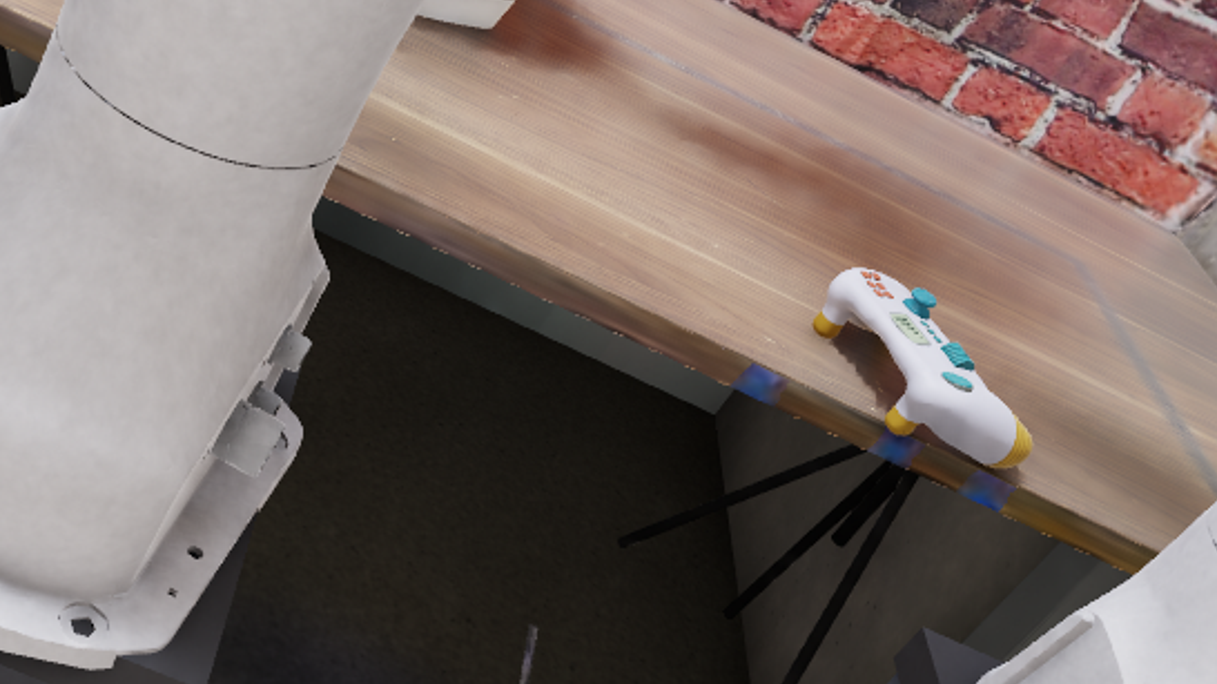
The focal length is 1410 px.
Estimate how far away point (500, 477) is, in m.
2.18
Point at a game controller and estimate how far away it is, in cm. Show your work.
Pixel: (964, 422)
Edge pixels: (843, 272), (990, 467)
Apparent size = sqrt((990 - 843)^2 + (467 - 272)^2) = 244 px
Real size: about 15.5 cm
Depth = focal length * real size / apparent size = 1410 * 15.5 / 244 = 89.6 cm
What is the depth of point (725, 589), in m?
2.21
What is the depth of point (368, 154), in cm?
87.1
